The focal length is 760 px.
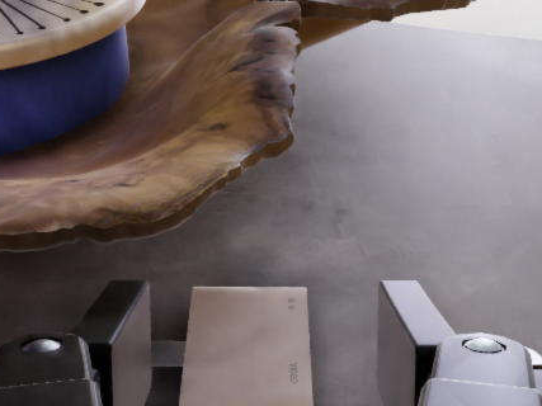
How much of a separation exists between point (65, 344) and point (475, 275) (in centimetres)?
12.2

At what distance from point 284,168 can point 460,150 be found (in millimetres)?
56

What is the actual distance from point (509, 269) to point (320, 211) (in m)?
0.052

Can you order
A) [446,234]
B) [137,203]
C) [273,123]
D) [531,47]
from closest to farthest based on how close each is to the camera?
[137,203], [273,123], [446,234], [531,47]

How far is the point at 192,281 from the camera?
0.187 meters

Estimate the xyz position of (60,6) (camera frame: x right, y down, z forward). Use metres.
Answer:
(-0.056, -0.052, 0.200)

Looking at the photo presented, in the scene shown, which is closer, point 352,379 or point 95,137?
point 352,379

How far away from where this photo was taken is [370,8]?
20.5cm

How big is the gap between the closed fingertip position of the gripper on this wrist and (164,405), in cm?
3.0

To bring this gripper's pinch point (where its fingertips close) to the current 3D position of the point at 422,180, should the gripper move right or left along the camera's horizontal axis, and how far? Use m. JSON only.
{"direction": "right", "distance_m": 0.046}

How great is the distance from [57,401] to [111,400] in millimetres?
37

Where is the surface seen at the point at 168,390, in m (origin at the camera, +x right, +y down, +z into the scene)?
(-0.022, 0.040, 0.160)

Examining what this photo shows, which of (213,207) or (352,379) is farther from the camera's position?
(213,207)

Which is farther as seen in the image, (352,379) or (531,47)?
(531,47)

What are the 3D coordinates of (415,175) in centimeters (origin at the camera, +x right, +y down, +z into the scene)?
(4.3, -0.8, 22.5)

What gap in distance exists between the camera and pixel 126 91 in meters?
0.236

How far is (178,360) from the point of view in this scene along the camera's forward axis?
6.27 inches

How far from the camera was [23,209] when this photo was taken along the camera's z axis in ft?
0.413

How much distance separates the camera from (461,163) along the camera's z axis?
9.12 inches

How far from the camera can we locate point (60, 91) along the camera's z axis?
0.670 ft

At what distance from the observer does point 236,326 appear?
16.2 cm

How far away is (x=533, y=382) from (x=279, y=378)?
0.236 feet

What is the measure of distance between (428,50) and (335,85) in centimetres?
4.9

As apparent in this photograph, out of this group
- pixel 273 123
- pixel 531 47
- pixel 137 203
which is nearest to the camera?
pixel 137 203

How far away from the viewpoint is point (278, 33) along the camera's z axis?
0.184 metres

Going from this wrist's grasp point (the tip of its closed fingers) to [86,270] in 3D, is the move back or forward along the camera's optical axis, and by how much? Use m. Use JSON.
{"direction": "forward", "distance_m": 0.044}

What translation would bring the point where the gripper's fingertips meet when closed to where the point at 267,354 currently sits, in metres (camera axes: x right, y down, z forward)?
(0.001, 0.007, 0.012)
